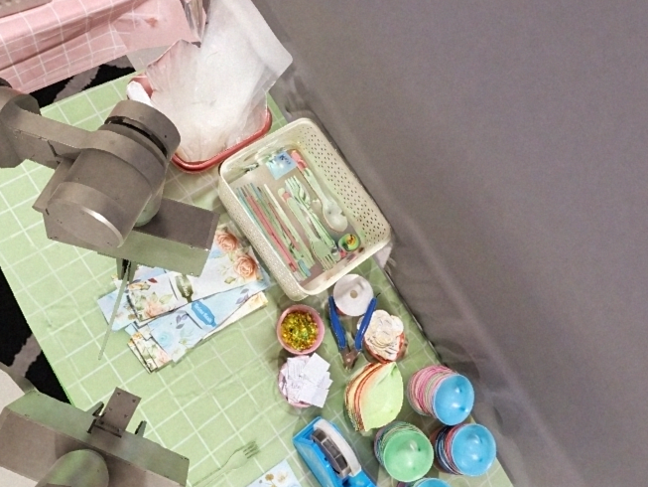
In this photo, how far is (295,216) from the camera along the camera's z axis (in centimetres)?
107.9

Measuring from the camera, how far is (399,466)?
995 mm

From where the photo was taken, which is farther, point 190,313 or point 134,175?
point 190,313

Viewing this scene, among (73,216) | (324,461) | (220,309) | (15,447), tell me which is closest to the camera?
(73,216)

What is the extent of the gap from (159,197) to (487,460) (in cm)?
70.0

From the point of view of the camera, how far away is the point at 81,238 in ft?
1.562

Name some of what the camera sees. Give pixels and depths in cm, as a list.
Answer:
- blue tape dispenser [328, 455]: 96.0 cm
- blue handled pliers [341, 340]: 106.4 cm

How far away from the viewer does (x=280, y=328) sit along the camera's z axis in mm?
1044

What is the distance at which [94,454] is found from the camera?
0.511 metres

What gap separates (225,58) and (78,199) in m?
0.580

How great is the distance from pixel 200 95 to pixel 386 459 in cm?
61.5

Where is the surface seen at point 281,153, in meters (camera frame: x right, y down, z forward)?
(-0.077, -0.162, 1.132)

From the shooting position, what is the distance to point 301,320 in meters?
1.046

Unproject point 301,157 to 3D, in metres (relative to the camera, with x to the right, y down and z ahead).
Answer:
(-0.041, -0.153, 1.122)

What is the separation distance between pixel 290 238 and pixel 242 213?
104 mm

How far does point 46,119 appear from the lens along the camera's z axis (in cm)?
47.0

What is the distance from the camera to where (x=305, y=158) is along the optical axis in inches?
44.84
